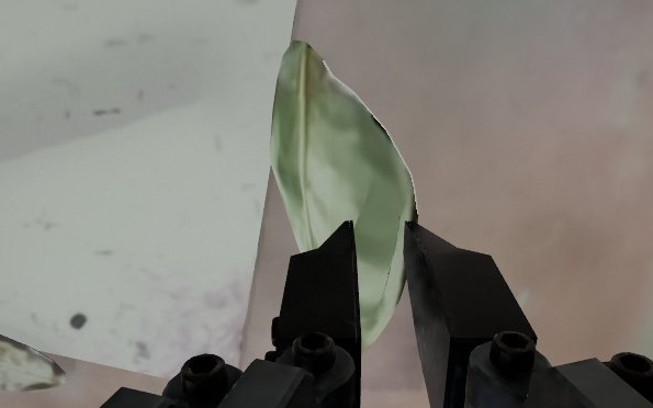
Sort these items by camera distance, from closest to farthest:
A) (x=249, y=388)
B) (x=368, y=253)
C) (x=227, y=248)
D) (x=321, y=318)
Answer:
(x=249, y=388) < (x=321, y=318) < (x=368, y=253) < (x=227, y=248)

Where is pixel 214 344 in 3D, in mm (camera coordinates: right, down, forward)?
(-48, 62, 231)

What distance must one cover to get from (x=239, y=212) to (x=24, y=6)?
9.8 centimetres

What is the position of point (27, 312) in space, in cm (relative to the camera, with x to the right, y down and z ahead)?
(-12.9, 4.8, 23.4)

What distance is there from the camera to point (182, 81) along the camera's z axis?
19.3 cm

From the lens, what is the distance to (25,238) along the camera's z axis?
0.22 m

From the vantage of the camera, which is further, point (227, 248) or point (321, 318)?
point (227, 248)

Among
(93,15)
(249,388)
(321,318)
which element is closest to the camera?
(249,388)

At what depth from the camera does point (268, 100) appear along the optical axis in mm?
193

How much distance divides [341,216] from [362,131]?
0.068 ft

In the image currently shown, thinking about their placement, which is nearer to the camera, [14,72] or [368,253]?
[368,253]

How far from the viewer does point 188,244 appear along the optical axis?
21.5 cm

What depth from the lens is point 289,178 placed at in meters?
0.15

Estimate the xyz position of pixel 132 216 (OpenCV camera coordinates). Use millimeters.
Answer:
(-76, 6, 213)

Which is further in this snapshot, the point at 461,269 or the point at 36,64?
the point at 36,64

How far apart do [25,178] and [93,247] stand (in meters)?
0.04

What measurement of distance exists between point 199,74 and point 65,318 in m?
0.12

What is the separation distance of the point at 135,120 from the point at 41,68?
0.04 m

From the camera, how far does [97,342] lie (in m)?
0.24

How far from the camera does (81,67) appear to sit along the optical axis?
0.639 ft

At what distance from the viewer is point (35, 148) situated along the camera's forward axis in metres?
0.21

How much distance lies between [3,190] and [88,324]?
2.53 inches

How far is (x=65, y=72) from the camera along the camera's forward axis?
7.71 inches
